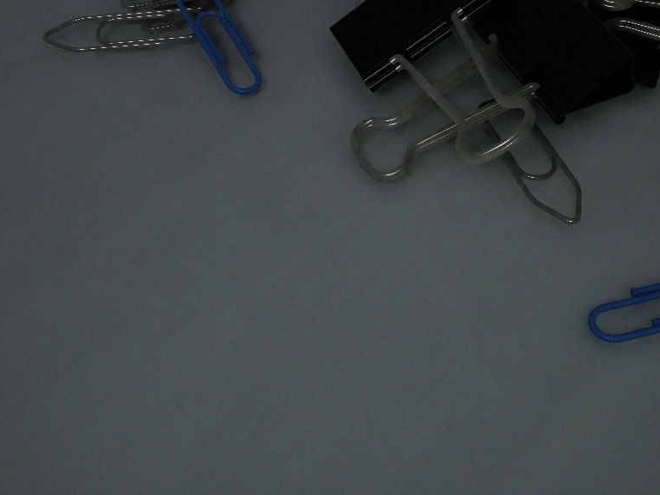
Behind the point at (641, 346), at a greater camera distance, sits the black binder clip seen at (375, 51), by 3.2 cm.
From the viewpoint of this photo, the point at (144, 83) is 17.5 cm away.
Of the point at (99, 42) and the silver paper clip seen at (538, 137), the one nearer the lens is the silver paper clip seen at (538, 137).
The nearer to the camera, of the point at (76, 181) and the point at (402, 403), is the point at (402, 403).
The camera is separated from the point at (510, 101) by 14.3 cm.
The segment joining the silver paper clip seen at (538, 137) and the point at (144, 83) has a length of 7.1 cm.
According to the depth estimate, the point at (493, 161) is 15.6 cm from the camera.
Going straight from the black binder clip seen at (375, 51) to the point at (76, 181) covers 5.4 cm.
